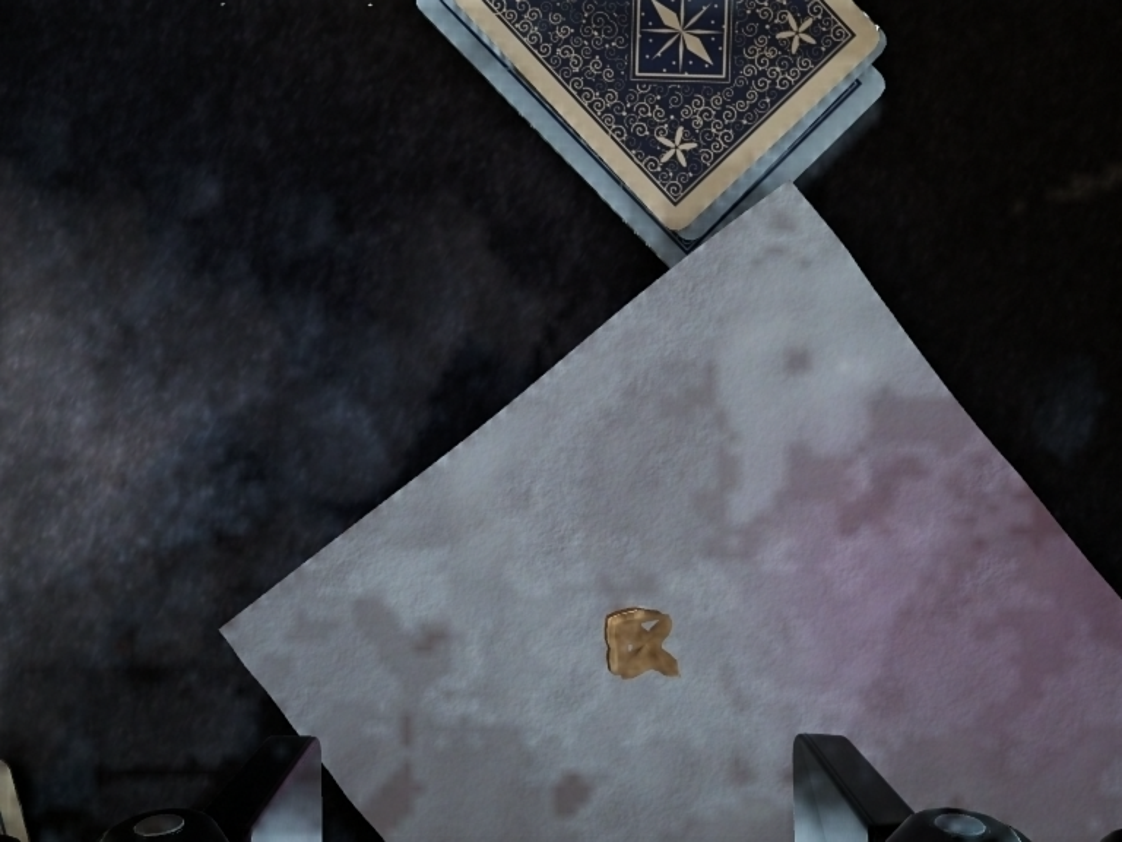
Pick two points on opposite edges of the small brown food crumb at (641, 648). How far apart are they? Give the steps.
True size ~ 1.5 cm
Edges: (640, 608), (643, 672)
Size in pixels = sqrt((643 - 640)**2 + (672 - 608)**2) = 64 px
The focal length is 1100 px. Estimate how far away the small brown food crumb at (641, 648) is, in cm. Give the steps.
Depth = focal length * true size / size in pixels = 1100 * 1.5 / 64 = 25.8 cm
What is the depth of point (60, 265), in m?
0.249
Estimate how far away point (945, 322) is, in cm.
25.0
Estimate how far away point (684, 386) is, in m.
0.242
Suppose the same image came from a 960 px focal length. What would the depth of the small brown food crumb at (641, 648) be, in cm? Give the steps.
Depth = focal length * true size / size in pixels = 960 * 1.5 / 64 = 22.5 cm
